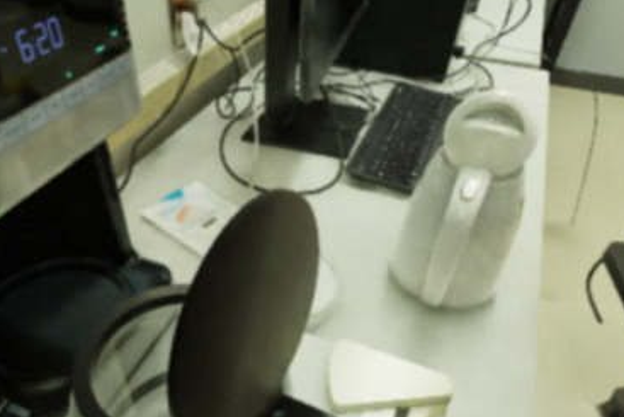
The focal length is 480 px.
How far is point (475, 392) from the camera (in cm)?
59.4
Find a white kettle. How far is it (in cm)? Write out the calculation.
Location: (463, 223)
Opposite edges: (433, 304), (504, 90)
Apparent span = √((504 - 433)² + (304 - 90)²) = 225 px
Real span ≈ 28.2 cm
Depth = focal length × real span / apparent span = 480 × 28.2 / 225 = 60.2 cm
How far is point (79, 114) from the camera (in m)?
0.301
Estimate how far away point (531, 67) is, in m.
1.392
